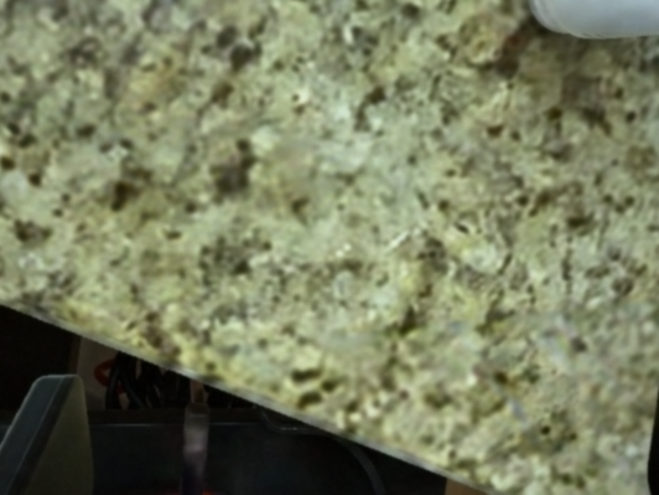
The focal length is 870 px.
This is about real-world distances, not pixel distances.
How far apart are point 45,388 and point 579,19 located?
0.263 metres

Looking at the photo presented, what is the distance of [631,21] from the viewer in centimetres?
28.4

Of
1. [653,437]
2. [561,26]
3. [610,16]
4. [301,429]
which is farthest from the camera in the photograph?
[301,429]

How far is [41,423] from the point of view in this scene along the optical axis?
11.5 centimetres

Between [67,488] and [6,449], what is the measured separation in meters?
0.014

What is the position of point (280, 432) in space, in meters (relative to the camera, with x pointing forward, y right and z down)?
(0.510, -0.029, 0.108)

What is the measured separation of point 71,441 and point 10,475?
17 mm

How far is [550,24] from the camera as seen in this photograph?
14.20 inches

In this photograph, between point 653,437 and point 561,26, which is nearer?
point 653,437

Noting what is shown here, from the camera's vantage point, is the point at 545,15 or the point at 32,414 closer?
the point at 32,414

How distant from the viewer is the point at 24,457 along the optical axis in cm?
10.9

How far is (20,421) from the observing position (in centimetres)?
11.6

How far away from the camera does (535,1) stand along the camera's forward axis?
1.179ft

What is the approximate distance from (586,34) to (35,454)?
0.927 ft

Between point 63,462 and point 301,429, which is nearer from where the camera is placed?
point 63,462

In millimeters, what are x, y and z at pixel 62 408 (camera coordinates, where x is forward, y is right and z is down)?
(119, -37, 22)

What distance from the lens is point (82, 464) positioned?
129 mm

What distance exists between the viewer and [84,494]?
131 millimetres

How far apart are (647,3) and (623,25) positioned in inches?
0.74

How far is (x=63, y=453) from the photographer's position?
12.0cm

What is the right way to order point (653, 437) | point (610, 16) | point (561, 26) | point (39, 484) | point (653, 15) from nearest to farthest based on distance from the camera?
point (39, 484) < point (653, 437) < point (653, 15) < point (610, 16) < point (561, 26)

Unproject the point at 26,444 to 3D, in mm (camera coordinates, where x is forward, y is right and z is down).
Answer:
(112, -39, 25)
